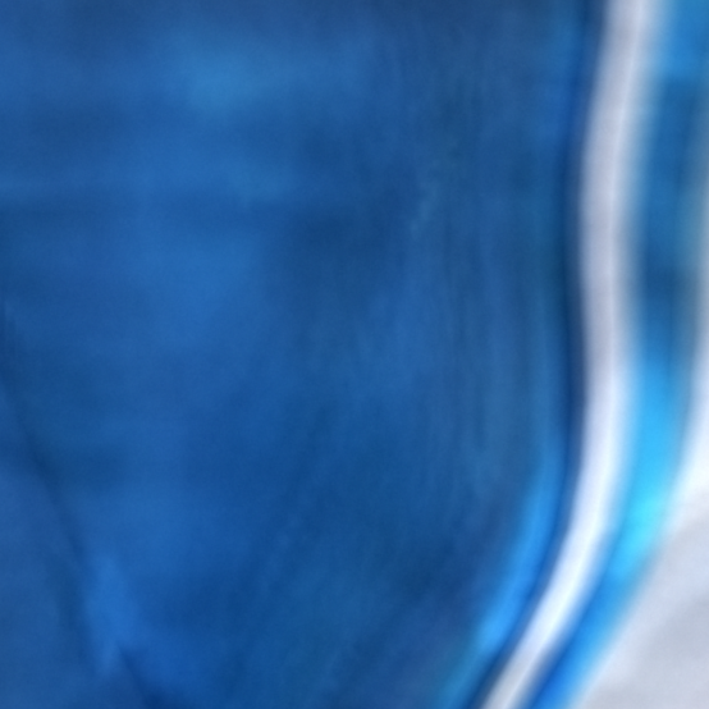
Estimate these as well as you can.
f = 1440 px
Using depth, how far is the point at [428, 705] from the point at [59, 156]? ~3.8 centimetres
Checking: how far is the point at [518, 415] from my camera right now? ~7.9 centimetres
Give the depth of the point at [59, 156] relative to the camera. ~8.5 centimetres
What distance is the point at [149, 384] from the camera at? ~8.9 centimetres
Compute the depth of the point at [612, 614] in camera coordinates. ~8.1 centimetres
